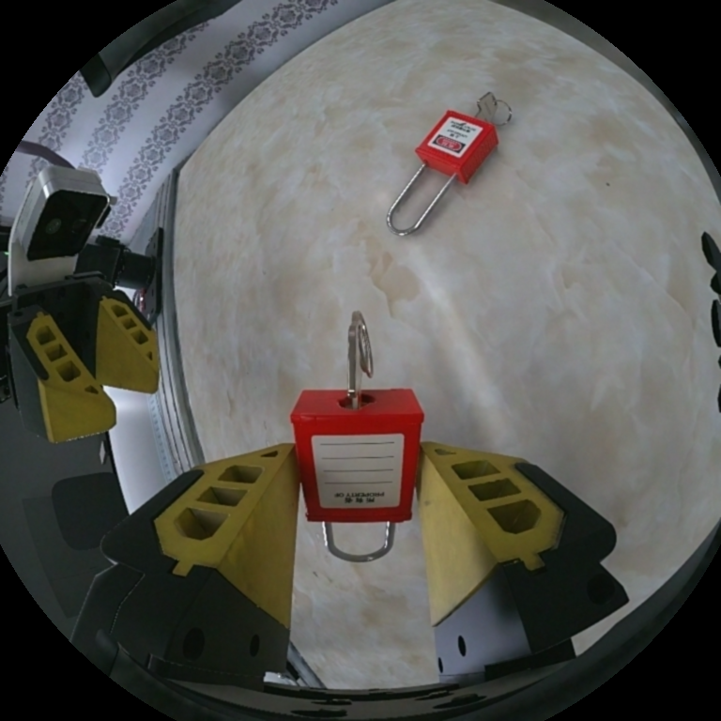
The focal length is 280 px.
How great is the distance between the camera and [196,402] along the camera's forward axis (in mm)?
286

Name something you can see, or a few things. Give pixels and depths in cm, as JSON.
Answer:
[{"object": "red padlock", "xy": [366, 467], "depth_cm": 8.1}, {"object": "key", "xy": [355, 332], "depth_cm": 7.1}]

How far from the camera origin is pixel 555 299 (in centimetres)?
12.8

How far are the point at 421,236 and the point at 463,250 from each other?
0.030 m

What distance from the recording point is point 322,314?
0.661 ft

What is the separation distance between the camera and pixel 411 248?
0.559ft

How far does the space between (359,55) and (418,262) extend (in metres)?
0.333

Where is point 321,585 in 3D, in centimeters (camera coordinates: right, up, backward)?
(-3.6, -20.6, -19.5)

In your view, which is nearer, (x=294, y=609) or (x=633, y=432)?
(x=633, y=432)

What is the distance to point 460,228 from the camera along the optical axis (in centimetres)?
15.5

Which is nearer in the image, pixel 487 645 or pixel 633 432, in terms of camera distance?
pixel 487 645

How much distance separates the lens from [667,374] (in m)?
0.090

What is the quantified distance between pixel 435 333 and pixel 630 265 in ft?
0.445

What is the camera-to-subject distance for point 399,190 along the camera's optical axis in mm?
175

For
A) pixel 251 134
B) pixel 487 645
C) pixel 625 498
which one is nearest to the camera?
pixel 487 645

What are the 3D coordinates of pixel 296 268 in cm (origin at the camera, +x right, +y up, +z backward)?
(-5.3, 7.6, -21.7)

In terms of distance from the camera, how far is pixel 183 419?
0.310 m

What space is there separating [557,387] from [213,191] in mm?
444
